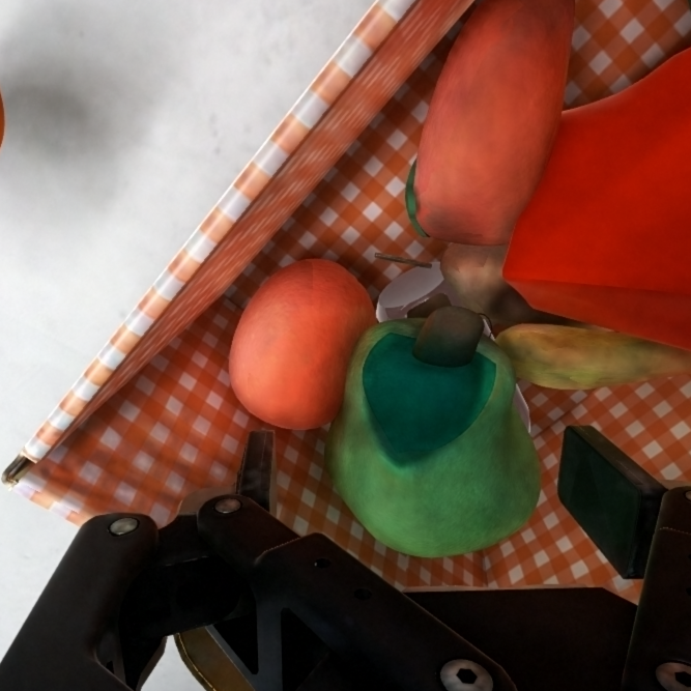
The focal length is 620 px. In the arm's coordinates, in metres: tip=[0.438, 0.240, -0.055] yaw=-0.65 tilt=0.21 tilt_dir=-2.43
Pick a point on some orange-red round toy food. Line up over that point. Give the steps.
Orange-red round toy food: at (271, 336)
Spot straight below the gripper: (395, 369)
Gap right in the picture: about -0.040 m
Gap up in the picture: about 0.023 m
Picture right, in the arm's axes = (cos(yaw), sin(yaw)) = (cos(-0.65), sin(-0.65)) = (0.796, -0.605)
Picture up, in the arm's axes = (-sin(yaw), cos(yaw)) = (0.605, 0.796)
Move = gap right * picture right + gap up * picture up = -0.040 * (0.796, -0.605) + 0.023 * (0.605, 0.796) = (-0.018, 0.043) m
New position = tip + move = (0.438, 0.240) + (-0.018, 0.043) = (0.420, 0.283) m
Length of the move = sqrt((-0.018)^2 + 0.043^2) = 0.047 m
Lined up already (within 0.02 m)? 0.047 >= 0.02, so no
